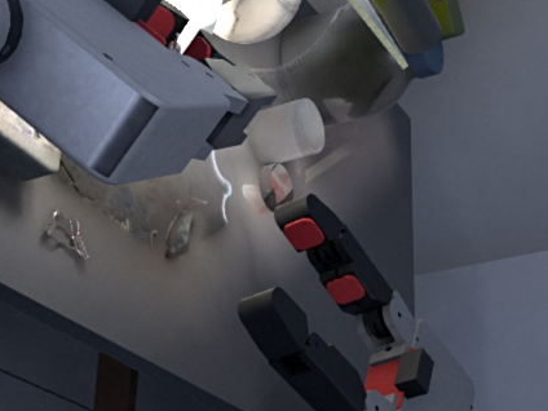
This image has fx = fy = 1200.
1. What is the distance between the camera and the white jar at column 292, row 137? Use feet. Just the number.
4.7
2. What's the camera depth reading for the point at column 273, row 58? Use feet. Just the number.
5.2
3. I want to know how far the white jar at column 292, row 137 is from the point at column 472, row 246. Use feet. Just the number.
3.5
4. Depth check: which is nearer the camera, the point at column 472, row 246 or the point at column 306, row 136?
point at column 306, row 136
5. Please report the distance between the lens and the point at column 44, row 215. Use feet. Just the number.
3.6
6. the camera and the point at column 401, row 73 less than 8 feet apart?
Yes.
7. Along the viewing direction, how far away is the point at column 309, row 124? Use feet. Just the number.
4.8
